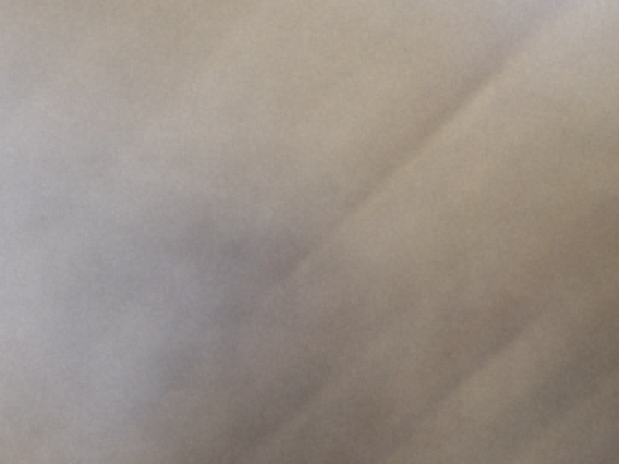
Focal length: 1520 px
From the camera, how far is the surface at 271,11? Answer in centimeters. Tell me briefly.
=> Around 9.9 cm.
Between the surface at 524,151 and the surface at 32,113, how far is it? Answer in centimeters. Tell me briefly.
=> My estimate is 3.4 cm.
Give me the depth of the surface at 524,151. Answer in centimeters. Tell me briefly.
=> About 10.3 cm from the camera.
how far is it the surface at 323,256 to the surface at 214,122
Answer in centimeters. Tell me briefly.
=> roughly 1.3 cm
